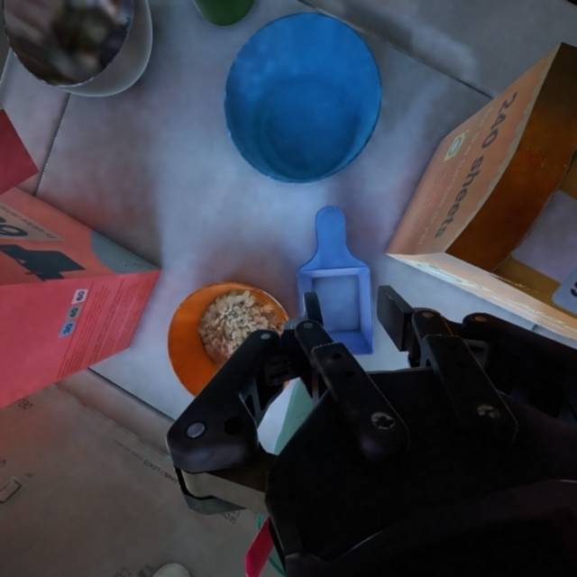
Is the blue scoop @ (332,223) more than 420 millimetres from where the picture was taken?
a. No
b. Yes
a. No
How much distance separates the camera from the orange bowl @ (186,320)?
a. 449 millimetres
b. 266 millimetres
b. 266 millimetres
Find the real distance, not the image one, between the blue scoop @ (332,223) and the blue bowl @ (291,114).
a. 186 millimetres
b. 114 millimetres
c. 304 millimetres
b. 114 millimetres
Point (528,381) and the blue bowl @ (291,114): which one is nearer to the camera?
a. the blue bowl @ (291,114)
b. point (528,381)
b. point (528,381)
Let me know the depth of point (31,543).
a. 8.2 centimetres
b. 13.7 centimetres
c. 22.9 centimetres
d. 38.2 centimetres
c. 22.9 centimetres
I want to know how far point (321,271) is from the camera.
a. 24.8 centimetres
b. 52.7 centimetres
a. 24.8 centimetres
